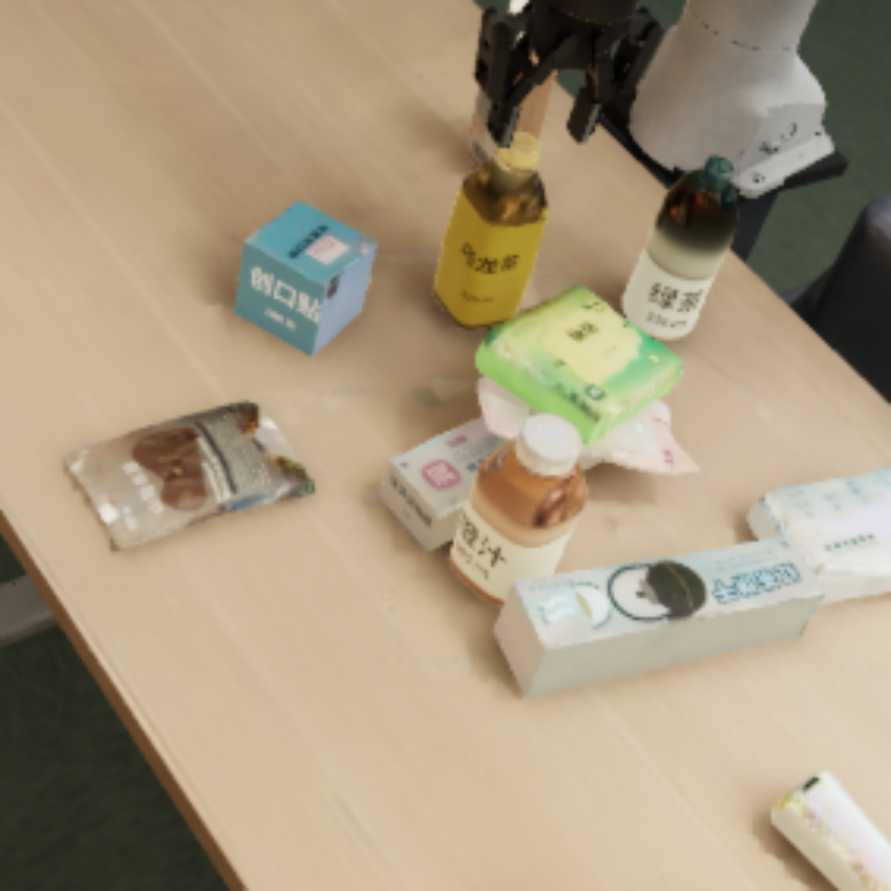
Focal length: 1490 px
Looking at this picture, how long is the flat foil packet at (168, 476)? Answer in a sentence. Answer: Measured end to end, the flat foil packet at (168, 476) is approximately 0.139 m.
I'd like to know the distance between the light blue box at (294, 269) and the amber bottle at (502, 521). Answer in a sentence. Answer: A straight line from the light blue box at (294, 269) to the amber bottle at (502, 521) would be 0.271 m long.
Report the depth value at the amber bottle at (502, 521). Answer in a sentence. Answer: The camera is separated from the amber bottle at (502, 521) by 0.975 m.
